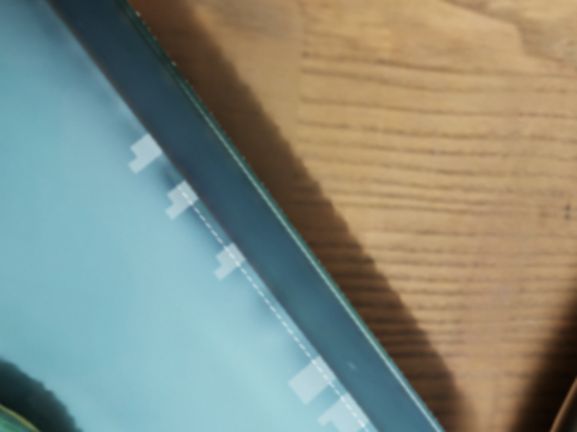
Input: what depth is the spot at pixel (321,296) at
I need it in millimeters. Tell me briefly.
Output: Estimated at 169 millimetres.
Input: Determine the distance from the spot at pixel (105,4) to the spot at pixel (288,233). I need it in millimeters. Tell me briefly.
Output: Just about 51 millimetres.
Input: How far does the camera sit from the spot at pixel (288,233) in millimeters? Tell me briefly.
Output: The spot at pixel (288,233) sits about 159 millimetres away.
Input: What is the distance between the camera and the spot at pixel (145,117) in millimeters? Tell me briefly.
Output: That's 176 millimetres.
Input: quick check: the spot at pixel (85,388) or the spot at pixel (105,4) closer to cam? Tell me briefly.
Output: The nearer one is the spot at pixel (105,4).
Input: distance from the spot at pixel (321,296) to the spot at pixel (269,298) in millimeters? Tell me briefly.
Output: My estimate is 28 millimetres.
Input: What distance separates the spot at pixel (126,162) from the camera in millimeters? Tell me briefly.
Output: Its depth is about 182 millimetres.
